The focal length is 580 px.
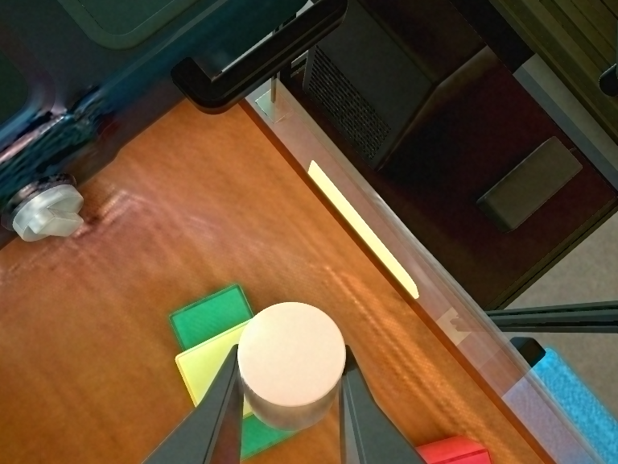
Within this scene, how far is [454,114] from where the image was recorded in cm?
83.8

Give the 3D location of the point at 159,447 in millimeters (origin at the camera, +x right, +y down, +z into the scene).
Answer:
(-32, 46, 126)

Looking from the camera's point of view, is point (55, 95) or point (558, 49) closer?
point (55, 95)

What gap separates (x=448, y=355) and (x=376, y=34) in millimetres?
369

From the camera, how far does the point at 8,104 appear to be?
0.227 meters

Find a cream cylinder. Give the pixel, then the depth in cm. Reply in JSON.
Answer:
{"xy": [284, 370], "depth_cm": 15.1}

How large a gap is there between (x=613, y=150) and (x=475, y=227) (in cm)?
52.6

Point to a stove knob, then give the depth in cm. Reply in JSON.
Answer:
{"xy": [64, 221], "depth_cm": 24.0}

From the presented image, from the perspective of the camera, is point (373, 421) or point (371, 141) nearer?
point (373, 421)

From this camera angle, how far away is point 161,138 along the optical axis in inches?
10.64

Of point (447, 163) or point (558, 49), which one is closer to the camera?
point (558, 49)

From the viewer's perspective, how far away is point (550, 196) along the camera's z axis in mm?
793

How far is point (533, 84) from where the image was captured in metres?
0.300

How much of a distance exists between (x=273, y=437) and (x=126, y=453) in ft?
0.228

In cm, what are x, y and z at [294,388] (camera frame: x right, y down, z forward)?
(-0.4, 4.0, 14.9)

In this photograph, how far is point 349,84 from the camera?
0.669 m

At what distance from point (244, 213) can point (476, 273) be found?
598 millimetres

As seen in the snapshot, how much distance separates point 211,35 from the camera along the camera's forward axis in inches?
9.57

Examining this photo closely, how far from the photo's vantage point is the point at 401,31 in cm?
52.5
